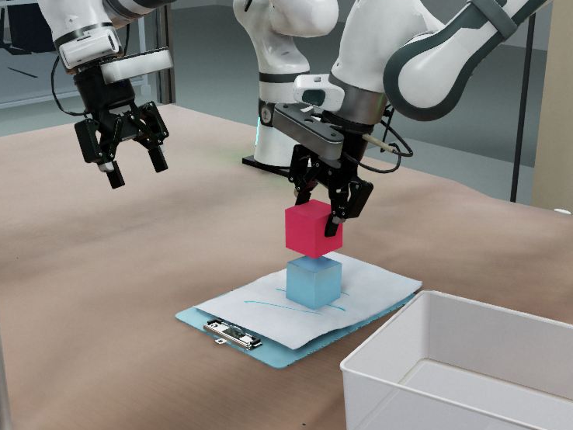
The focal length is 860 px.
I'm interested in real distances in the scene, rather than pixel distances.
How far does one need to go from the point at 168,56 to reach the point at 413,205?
68.7cm

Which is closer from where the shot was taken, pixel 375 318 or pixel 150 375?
pixel 150 375

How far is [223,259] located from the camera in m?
1.486

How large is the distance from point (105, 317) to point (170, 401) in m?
0.260

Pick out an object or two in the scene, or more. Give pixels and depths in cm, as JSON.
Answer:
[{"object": "red block", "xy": [308, 226], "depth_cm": 125.0}, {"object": "blue block", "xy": [317, 279], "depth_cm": 127.4}, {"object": "white plastic box", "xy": [480, 374], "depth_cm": 111.4}]

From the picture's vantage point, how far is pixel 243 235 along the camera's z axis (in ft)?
5.217

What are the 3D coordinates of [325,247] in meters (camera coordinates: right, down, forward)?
(0.058, 0.049, 1.272)

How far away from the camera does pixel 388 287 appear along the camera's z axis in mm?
1357

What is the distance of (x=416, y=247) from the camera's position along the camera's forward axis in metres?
1.536

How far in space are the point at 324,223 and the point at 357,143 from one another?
0.132 m

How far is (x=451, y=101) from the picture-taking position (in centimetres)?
105.8

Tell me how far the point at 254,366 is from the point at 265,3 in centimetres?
94.6

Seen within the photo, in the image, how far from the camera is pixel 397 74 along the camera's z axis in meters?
1.057

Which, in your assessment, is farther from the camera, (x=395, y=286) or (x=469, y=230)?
(x=469, y=230)

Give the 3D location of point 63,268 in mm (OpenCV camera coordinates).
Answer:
(-373, 91, 1451)

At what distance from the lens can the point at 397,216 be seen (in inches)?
66.19

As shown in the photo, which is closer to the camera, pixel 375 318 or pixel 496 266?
pixel 375 318

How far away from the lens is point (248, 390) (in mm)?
1093
